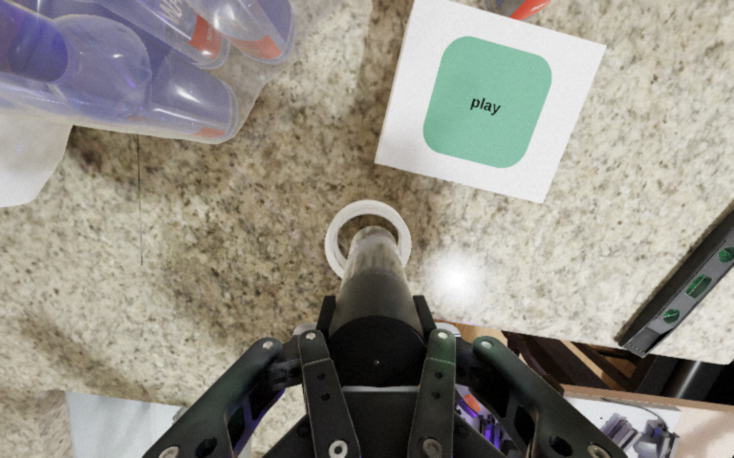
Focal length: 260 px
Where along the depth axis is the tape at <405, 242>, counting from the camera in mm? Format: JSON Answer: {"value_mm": 293}
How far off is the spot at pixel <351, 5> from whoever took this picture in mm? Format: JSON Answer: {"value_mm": 263}
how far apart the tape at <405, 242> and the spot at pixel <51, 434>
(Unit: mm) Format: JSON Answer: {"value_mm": 648}
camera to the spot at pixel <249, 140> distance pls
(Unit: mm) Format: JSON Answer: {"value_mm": 295}
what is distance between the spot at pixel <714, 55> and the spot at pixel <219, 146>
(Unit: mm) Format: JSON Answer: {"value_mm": 544}
